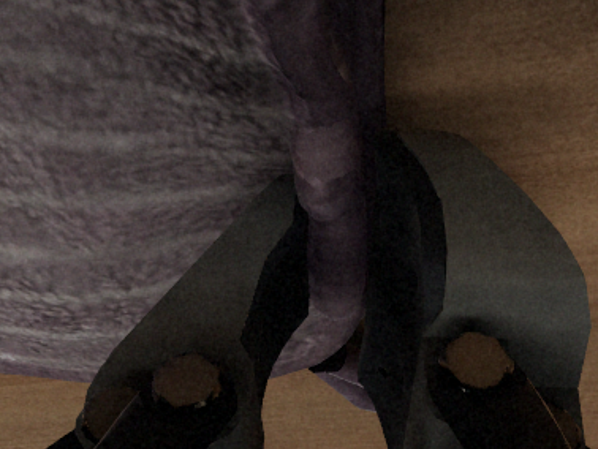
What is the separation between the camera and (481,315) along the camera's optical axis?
8.3 centimetres

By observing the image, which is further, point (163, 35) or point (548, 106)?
point (548, 106)

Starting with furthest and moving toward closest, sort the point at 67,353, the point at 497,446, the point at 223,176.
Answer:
the point at 67,353, the point at 223,176, the point at 497,446

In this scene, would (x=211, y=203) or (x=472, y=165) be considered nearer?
(x=472, y=165)

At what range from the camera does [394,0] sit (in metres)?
0.109

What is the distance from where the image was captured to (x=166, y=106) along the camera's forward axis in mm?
108

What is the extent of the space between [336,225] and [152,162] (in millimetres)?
30

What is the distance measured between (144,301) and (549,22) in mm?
90

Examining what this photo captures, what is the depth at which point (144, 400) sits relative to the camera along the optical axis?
0.272 ft

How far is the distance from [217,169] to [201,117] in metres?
0.012

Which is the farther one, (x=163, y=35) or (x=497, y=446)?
(x=163, y=35)

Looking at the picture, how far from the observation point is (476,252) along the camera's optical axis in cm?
8.1

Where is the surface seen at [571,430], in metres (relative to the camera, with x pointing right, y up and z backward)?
(0.032, -0.024, -0.084)

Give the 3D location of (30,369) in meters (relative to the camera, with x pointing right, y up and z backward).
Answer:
(-0.061, -0.033, -0.174)

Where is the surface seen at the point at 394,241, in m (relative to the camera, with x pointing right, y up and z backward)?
(0.013, -0.002, -0.102)

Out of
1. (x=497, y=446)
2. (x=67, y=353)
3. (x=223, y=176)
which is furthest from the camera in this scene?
(x=67, y=353)

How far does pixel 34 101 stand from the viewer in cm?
11.1

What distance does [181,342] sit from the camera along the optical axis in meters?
0.097

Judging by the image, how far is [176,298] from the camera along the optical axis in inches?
4.01

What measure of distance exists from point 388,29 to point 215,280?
1.85 inches

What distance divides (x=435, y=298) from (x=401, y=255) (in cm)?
1.9

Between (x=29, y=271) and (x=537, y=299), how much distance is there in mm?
94

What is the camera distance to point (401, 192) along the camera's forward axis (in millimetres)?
92
